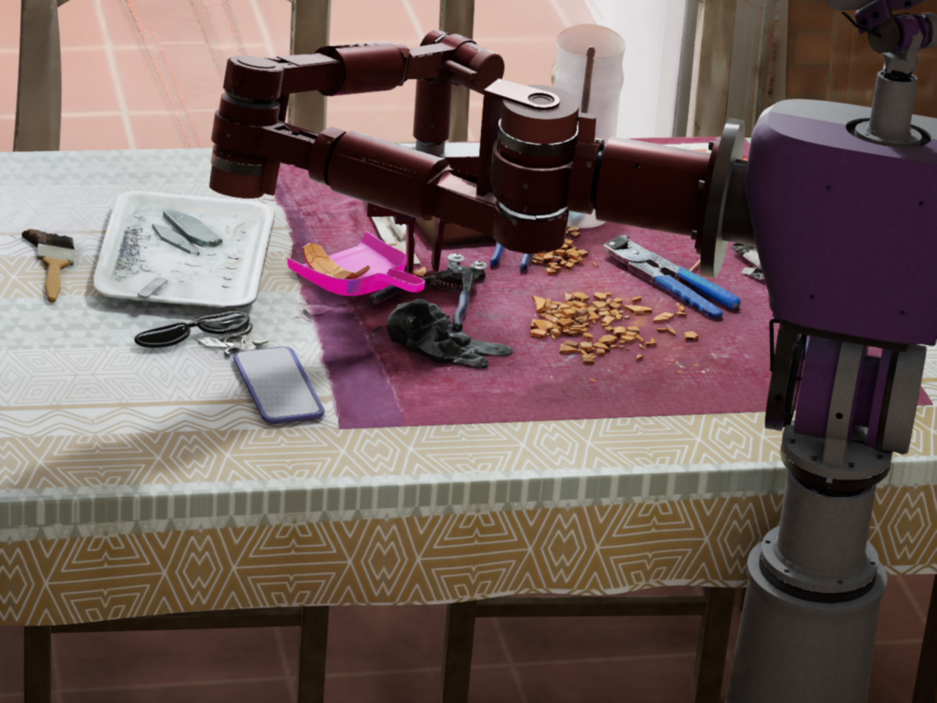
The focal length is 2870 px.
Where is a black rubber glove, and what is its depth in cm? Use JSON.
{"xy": [421, 328], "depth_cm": 359.2}
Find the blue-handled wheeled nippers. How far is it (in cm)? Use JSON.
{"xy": [461, 274], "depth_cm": 374.8}
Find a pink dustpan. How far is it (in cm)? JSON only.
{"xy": [375, 254], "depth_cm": 379.5}
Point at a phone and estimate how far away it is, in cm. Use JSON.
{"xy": [284, 393], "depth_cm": 345.0}
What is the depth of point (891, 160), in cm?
299.3
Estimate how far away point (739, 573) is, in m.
3.457
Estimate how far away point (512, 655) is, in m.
4.361
